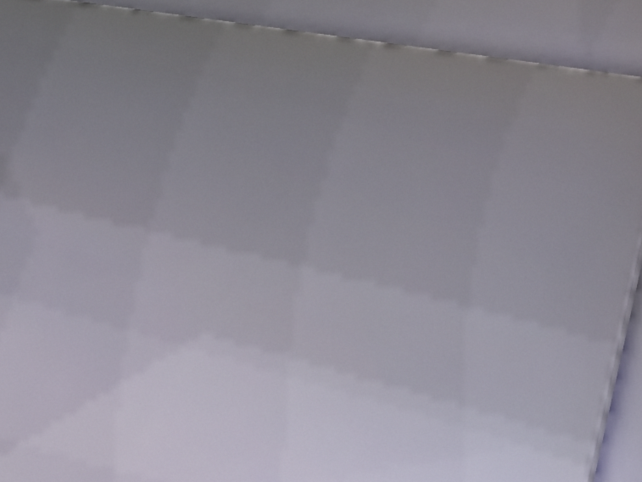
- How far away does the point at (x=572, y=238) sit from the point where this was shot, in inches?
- 8.7 in
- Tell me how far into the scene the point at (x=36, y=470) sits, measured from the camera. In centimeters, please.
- 26.4 cm
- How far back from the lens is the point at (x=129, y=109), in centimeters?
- 26.7 cm
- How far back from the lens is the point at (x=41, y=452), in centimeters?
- 26.5 cm
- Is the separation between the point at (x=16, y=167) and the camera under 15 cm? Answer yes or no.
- No
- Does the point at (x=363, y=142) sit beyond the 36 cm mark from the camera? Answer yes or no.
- No
